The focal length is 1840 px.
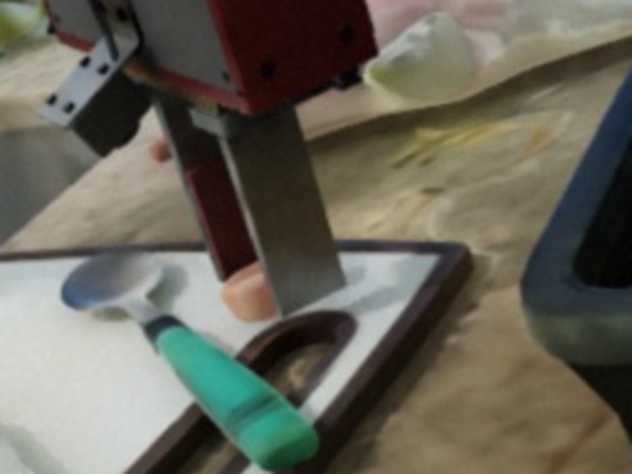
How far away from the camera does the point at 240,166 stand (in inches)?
22.46

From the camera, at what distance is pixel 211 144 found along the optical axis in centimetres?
62.0

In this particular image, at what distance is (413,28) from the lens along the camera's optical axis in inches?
28.99

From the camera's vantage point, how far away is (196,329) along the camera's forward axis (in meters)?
0.62

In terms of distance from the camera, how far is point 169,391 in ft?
1.93

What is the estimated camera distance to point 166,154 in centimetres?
81.1

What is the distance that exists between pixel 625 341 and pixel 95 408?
24.0 centimetres

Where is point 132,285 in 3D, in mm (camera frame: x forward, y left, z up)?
(671, 67, -17)

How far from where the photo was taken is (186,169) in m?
0.62

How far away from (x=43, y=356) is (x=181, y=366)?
85mm

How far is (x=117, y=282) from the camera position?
0.68 metres

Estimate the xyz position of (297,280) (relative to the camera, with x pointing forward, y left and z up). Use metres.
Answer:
(0.592, 0.006, -0.014)

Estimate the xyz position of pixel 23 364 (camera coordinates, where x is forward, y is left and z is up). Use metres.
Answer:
(0.643, 0.103, -0.045)

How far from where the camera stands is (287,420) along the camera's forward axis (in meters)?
0.53
